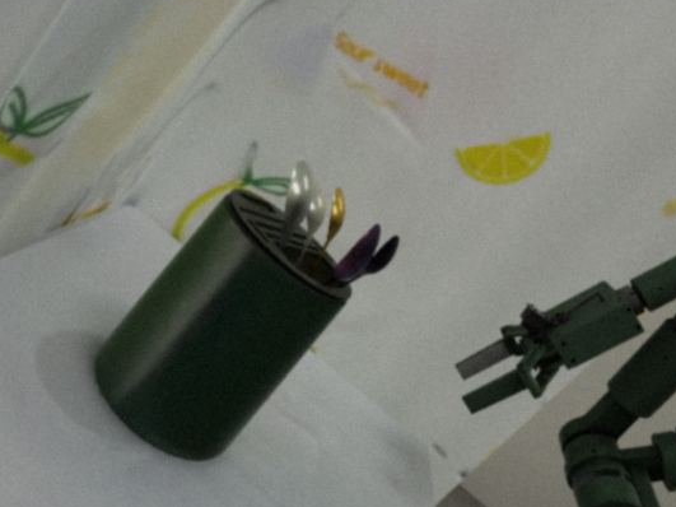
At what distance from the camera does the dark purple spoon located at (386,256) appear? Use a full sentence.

The dark purple spoon located at (386,256) lies at roughly 59.0 cm from the camera.

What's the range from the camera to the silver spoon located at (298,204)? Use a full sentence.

Along the camera's viewing axis, the silver spoon located at (298,204) is 56.7 cm out.

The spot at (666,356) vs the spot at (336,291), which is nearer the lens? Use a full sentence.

For the spot at (666,356) versus the spot at (336,291), closer to the camera is the spot at (336,291).

